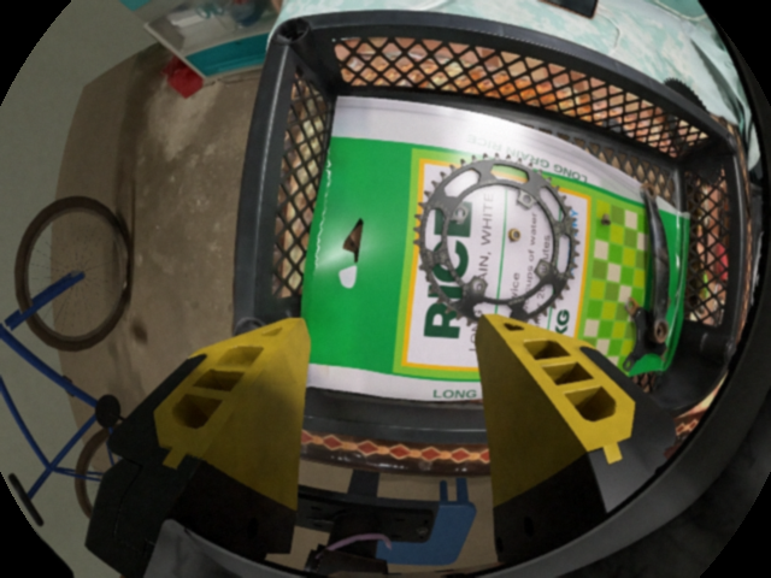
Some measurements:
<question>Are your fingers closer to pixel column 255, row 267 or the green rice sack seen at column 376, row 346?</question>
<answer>pixel column 255, row 267</answer>
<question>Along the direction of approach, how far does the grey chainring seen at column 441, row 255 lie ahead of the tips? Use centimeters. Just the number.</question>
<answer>15.4</answer>
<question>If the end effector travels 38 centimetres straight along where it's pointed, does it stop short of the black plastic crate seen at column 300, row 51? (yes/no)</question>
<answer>no</answer>
